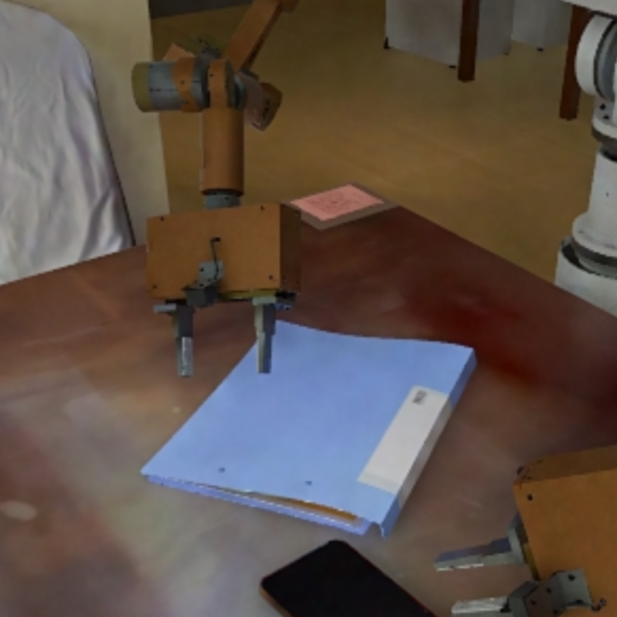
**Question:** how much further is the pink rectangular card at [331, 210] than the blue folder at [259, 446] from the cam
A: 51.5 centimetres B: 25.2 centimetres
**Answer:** A

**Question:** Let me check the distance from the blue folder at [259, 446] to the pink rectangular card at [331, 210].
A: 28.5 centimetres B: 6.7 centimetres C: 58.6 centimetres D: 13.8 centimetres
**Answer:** C

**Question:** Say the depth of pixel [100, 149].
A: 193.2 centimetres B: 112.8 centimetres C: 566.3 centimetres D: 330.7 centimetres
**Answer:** A

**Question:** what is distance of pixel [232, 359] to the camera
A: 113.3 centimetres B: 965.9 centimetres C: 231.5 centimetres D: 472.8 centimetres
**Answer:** A

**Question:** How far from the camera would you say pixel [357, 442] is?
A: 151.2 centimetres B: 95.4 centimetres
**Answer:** B

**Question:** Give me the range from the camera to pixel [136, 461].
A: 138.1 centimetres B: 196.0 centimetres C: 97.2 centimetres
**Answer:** C

